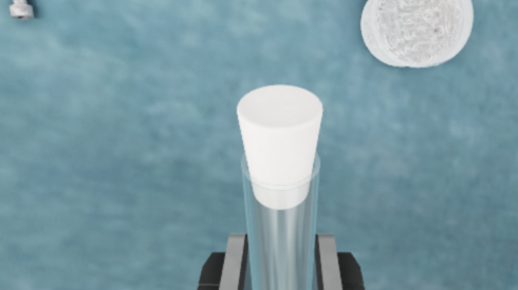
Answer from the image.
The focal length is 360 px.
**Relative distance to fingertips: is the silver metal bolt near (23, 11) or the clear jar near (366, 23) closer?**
The clear jar.

